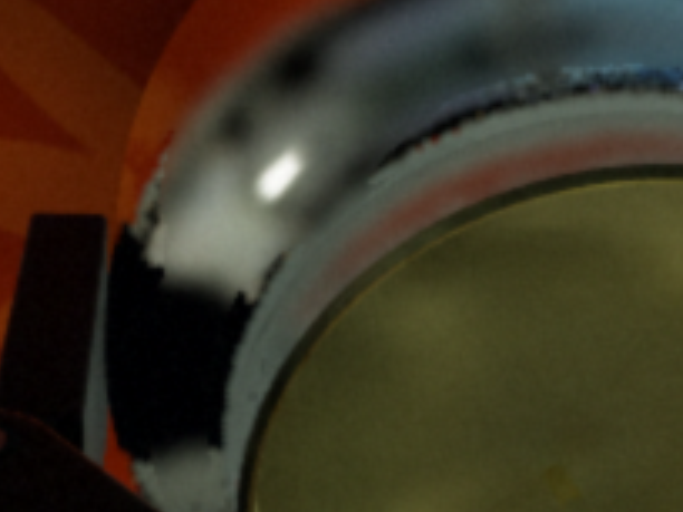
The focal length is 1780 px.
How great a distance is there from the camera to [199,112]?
0.478ft

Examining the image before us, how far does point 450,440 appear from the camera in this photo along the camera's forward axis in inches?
5.84

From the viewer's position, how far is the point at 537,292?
0.14 meters

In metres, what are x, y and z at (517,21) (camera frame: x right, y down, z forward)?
(0.013, -0.018, 0.137)

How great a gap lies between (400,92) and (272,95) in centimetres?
1.0

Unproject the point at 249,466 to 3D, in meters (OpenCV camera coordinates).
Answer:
(-0.007, 0.016, 0.132)

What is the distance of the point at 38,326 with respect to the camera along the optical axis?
0.14 m

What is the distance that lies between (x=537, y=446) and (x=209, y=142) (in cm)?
3.7

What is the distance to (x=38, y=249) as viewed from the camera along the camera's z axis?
0.15m

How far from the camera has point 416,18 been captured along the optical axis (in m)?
0.14

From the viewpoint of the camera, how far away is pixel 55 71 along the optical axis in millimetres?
222

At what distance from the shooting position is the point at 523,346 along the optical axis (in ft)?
0.48

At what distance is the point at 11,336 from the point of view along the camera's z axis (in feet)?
0.44

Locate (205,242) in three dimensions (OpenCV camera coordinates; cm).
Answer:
(-1.1, -0.1, 14.3)

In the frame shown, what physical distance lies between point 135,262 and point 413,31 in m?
0.03
